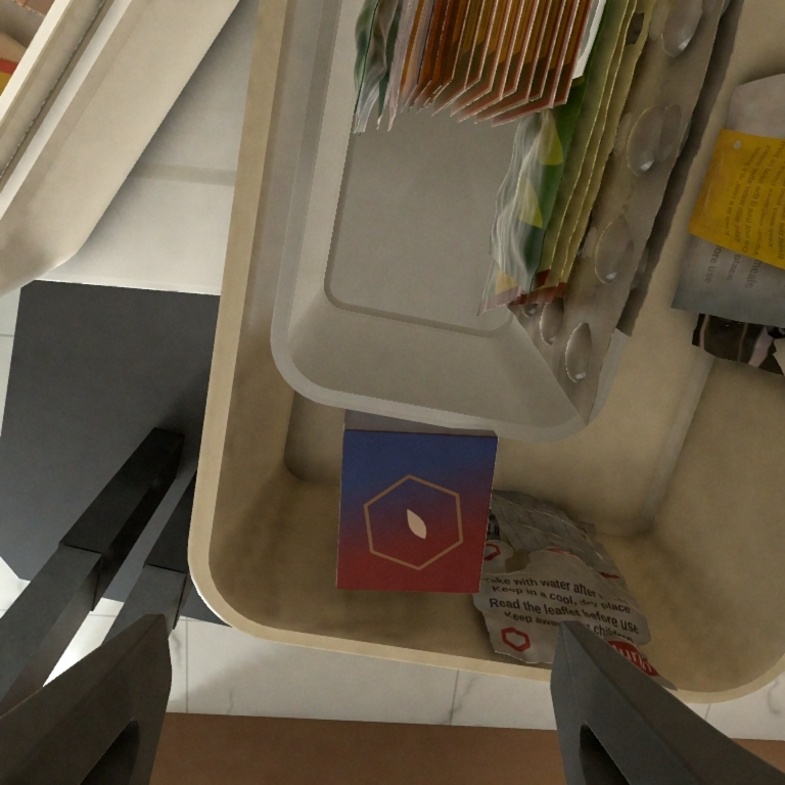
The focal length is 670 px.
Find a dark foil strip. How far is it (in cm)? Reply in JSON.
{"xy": [717, 332], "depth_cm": 23.0}
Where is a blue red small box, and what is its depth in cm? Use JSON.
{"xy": [390, 499], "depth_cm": 16.3}
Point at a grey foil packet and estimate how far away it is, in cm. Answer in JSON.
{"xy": [544, 528], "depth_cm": 24.8}
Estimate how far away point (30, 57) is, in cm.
9.8
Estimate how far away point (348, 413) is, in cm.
16.8
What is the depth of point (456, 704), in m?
1.57
